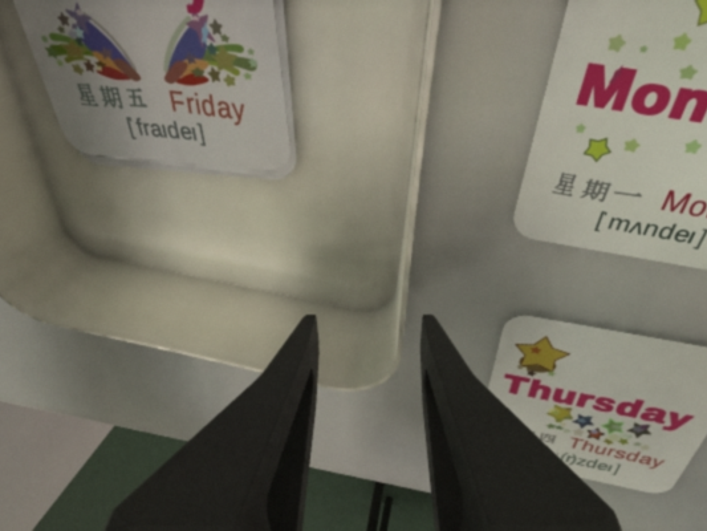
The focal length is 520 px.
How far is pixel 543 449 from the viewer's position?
0.09 meters

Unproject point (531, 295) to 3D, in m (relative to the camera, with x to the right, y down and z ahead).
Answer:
(0.075, 0.012, 0.215)

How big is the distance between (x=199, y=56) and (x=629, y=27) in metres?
0.14

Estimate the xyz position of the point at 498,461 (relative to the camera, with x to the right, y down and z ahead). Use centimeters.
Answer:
(2.4, 3.2, 8.5)

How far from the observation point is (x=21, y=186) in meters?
0.23

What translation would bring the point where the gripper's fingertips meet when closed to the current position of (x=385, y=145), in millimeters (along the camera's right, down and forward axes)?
(7, -62, 42)

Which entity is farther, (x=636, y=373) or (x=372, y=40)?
(x=636, y=373)

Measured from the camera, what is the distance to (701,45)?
149mm

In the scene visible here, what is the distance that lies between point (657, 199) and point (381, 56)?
10.7cm

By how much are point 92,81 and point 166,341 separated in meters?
0.11

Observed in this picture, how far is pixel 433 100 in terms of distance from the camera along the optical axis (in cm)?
18.1

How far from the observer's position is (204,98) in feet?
0.63

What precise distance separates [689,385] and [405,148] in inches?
6.24

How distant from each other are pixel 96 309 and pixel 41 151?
0.240 feet

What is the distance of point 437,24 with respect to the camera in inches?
4.96

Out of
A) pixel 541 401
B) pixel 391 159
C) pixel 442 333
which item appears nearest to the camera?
pixel 442 333

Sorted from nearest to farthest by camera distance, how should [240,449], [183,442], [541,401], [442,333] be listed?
1. [240,449]
2. [442,333]
3. [541,401]
4. [183,442]

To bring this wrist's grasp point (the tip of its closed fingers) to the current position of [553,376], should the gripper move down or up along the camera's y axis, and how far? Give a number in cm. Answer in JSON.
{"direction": "down", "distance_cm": 3.2}

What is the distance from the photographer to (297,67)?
0.597 feet

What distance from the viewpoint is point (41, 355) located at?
332mm

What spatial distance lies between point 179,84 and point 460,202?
0.11m

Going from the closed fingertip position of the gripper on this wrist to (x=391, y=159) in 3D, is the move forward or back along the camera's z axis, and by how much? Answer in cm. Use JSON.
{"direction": "forward", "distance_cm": 4.5}

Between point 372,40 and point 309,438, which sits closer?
point 309,438

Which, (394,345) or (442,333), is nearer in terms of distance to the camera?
(442,333)

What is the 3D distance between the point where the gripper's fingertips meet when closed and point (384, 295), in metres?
0.08

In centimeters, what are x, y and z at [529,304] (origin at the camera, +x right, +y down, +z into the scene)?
(7.5, 1.7, 21.8)

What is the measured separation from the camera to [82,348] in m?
0.32
